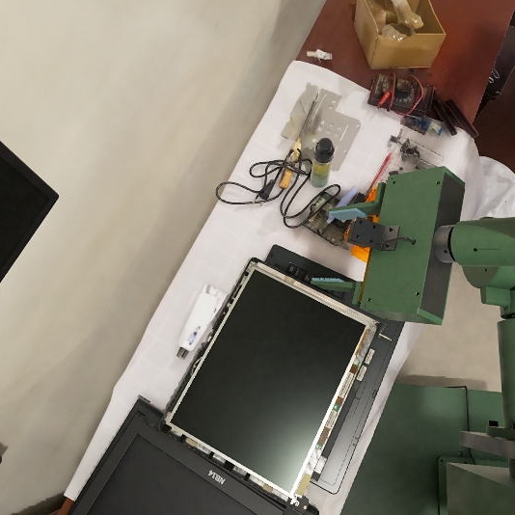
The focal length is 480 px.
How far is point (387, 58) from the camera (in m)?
1.00
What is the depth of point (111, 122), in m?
0.70
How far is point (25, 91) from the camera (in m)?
0.52
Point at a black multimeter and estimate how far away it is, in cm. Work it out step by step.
Location: (406, 95)
Edge pixels: (400, 112), (408, 81)
Apparent size = √((408 - 400)² + (112 - 81)²) = 32 px
Actual size ≈ 6.9 cm
Distance from the camera = focal length × actual size / apparent size = 480 × 6.9 / 32 = 103.5 cm
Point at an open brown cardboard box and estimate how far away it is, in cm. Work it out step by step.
Location: (390, 16)
Edge pixels: (354, 23), (438, 20)
Apparent size = √((438 - 354)² + (23 - 20)²) = 84 px
Actual size ≈ 18.2 cm
Distance from the camera = focal length × actual size / apparent size = 480 × 18.2 / 84 = 104.0 cm
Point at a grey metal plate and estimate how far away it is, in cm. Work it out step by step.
Location: (292, 124)
Edge pixels: (291, 110), (353, 141)
Apparent size = √((353 - 291)² + (141 - 110)²) = 69 px
Actual size ≈ 14.4 cm
Distance from the camera = focal length × actual size / apparent size = 480 × 14.4 / 69 = 100.2 cm
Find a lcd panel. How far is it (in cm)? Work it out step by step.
Location: (280, 432)
Edge pixels: (229, 472), (328, 294)
Apparent size = √((328 - 229)² + (472 - 294)²) = 204 px
Actual size ≈ 32.9 cm
Distance from the camera = focal length × actual size / apparent size = 480 × 32.9 / 204 = 77.4 cm
